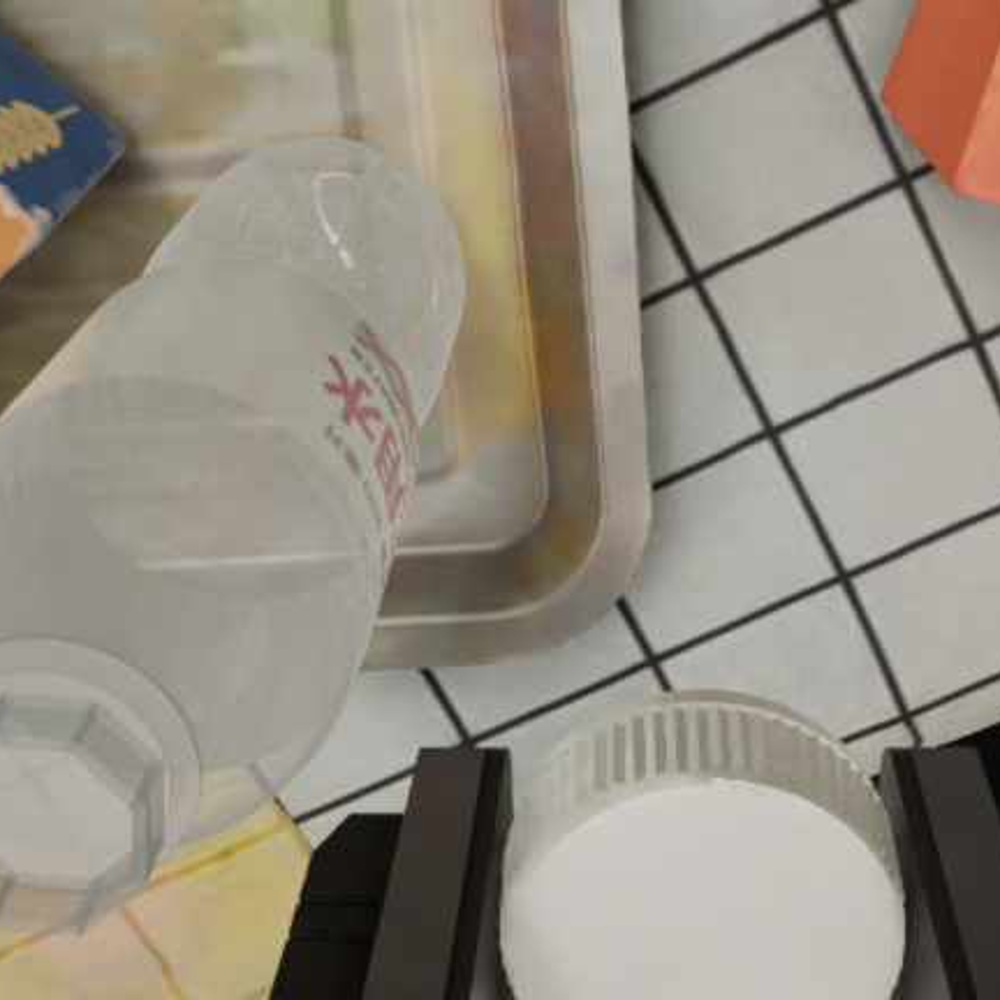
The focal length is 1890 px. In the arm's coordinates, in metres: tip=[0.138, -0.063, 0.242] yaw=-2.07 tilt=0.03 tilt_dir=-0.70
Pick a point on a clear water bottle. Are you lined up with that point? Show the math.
Clear water bottle: pixel (70, 565)
Going straight down, the gripper lands at: (655, 165)
Gap right in the image ≈ -0.065 m
Gap up in the image ≈ 0.000 m
Image right, in the arm's axes = (cos(yaw), sin(yaw)) = (cos(-2.07), sin(-2.07)) = (-0.479, -0.878)
Image up, in the arm's axes = (-sin(yaw), cos(yaw)) = (0.878, -0.479)
Move = gap right × image right + gap up × image up = -0.065 × (-0.479, -0.878) + 0.000 × (0.878, -0.479) = (0.031, 0.057) m
New position = tip + move = (0.138, -0.063) + (0.031, 0.057) = (0.169, -0.006) m
Length of the move = √(0.031² + 0.057²) = 0.065 m
Lined up (within 0.02 m)? 0.065 ≥ 0.02, so no
